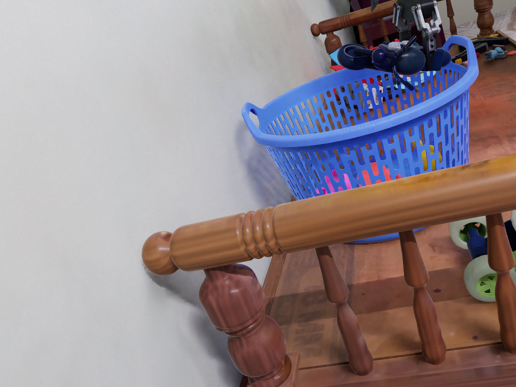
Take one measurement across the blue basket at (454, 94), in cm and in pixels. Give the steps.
Physical size ≈ 38.3 cm
Edge pixels: (271, 157), (468, 96)
Size in pixels = √((468 - 271)² + (157 - 96)²) = 206 px
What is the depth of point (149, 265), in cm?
60.0
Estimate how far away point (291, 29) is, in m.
1.873
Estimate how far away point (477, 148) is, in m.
1.179
